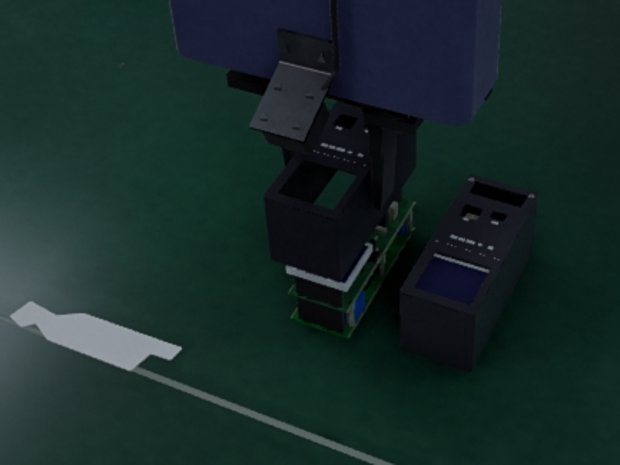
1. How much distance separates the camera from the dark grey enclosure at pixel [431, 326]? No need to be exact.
roughly 57 cm
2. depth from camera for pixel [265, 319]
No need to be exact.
roughly 62 cm
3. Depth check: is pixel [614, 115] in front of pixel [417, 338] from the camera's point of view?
no
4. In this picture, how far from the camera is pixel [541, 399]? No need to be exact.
roughly 57 cm
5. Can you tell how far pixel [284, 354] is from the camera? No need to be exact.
roughly 60 cm
